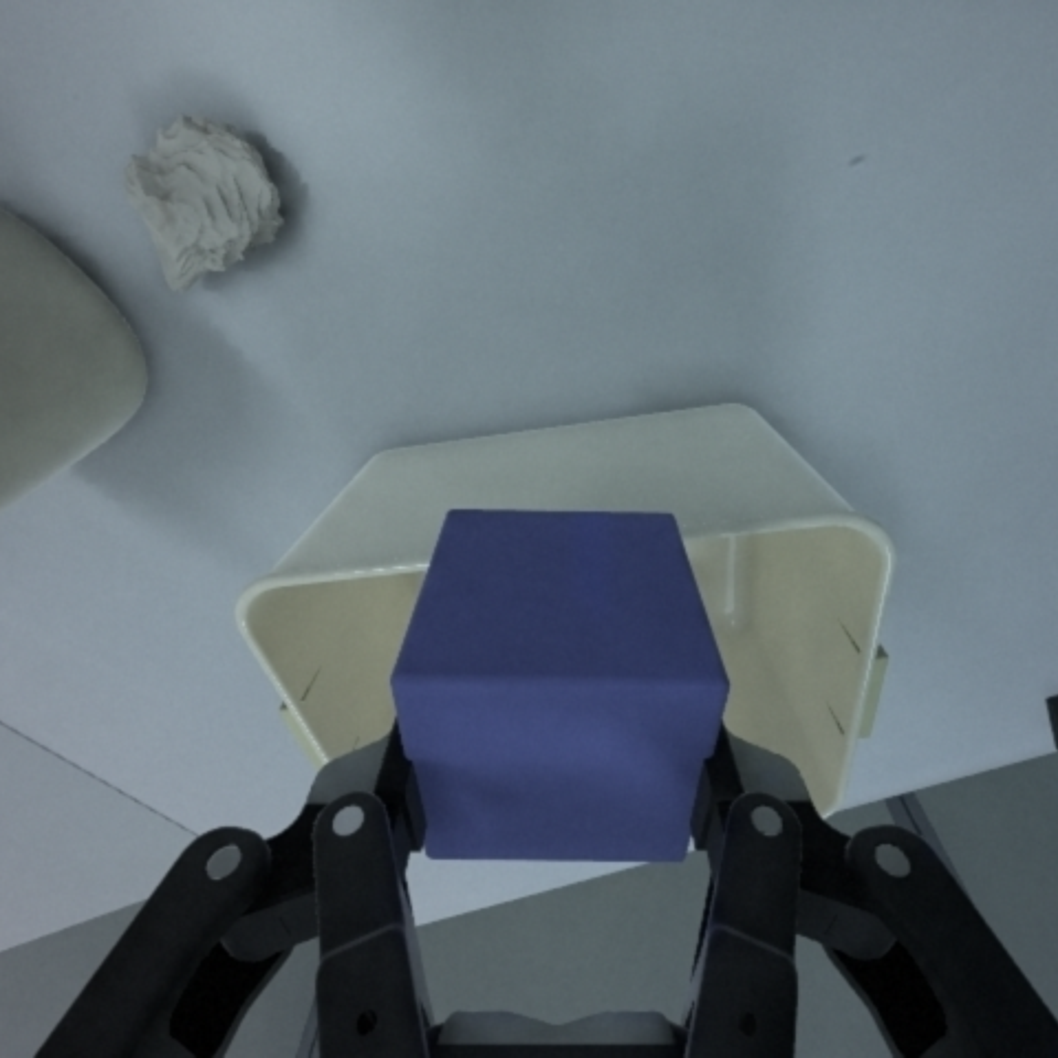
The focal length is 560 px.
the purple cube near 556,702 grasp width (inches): 2.3
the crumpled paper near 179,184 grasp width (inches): 2.2
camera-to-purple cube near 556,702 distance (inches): 3.9
